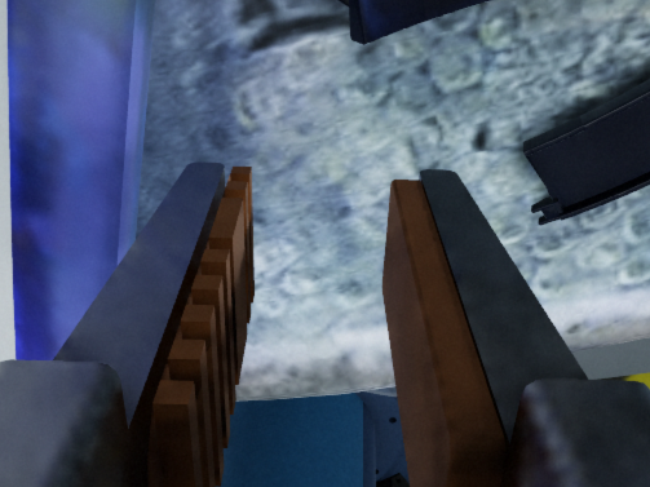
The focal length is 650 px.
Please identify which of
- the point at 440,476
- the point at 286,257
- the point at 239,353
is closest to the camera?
the point at 440,476

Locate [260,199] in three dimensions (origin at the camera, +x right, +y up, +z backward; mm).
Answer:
(-15, 10, -144)

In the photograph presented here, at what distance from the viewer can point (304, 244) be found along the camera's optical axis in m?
0.150

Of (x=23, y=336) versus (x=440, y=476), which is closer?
(x=440, y=476)

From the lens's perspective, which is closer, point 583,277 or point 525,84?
point 525,84

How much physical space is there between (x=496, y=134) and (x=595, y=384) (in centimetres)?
11.0

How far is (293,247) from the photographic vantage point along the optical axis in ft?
0.492

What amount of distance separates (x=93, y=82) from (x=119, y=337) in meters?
0.067

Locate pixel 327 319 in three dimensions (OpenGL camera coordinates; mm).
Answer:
(1, -19, -160)

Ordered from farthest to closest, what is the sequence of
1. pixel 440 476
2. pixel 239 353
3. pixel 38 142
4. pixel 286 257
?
pixel 286 257 → pixel 38 142 → pixel 239 353 → pixel 440 476

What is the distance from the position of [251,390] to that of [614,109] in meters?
0.110

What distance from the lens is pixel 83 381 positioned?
0.104 feet

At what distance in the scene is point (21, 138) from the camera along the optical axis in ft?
0.333

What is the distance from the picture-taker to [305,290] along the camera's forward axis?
0.156 meters

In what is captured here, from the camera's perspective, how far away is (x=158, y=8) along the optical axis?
0.409 feet

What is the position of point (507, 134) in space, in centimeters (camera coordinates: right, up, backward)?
(3.8, 2.3, -13.6)

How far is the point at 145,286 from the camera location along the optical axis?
0.157 ft

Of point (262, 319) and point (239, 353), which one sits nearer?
point (239, 353)

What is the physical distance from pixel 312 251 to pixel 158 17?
0.197ft

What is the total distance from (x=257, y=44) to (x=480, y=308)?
0.096 m

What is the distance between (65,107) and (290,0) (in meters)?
0.049

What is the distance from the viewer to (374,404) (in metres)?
0.743

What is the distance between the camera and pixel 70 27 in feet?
0.307
